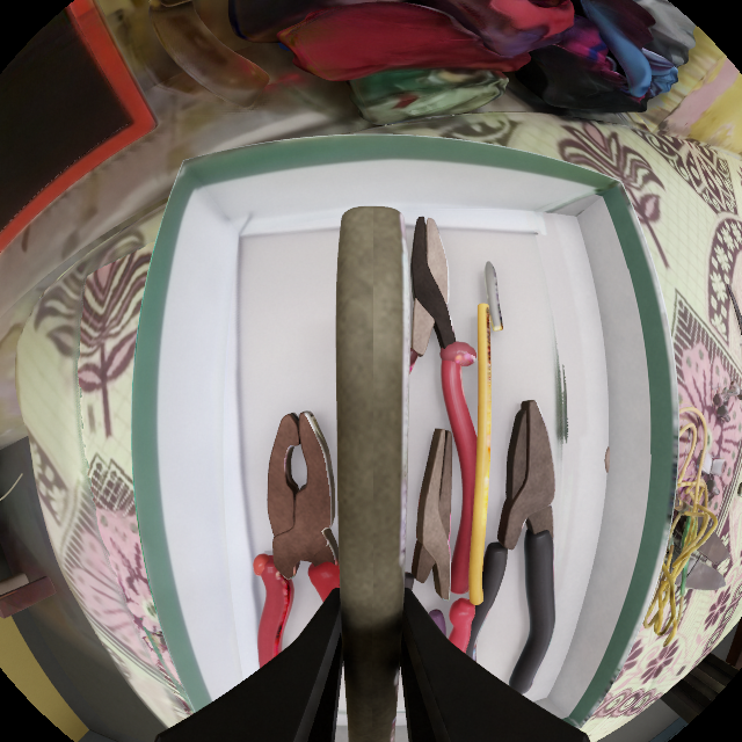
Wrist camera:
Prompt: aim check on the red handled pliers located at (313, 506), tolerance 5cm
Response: Yep.

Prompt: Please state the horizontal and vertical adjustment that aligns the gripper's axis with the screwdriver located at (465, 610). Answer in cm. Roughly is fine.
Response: right by 5 / down by 5

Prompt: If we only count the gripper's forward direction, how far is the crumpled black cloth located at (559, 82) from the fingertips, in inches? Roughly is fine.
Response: 5

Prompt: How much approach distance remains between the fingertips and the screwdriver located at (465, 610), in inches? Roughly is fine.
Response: 1

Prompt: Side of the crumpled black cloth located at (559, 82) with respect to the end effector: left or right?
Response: right

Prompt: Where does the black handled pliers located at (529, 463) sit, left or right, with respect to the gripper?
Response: right

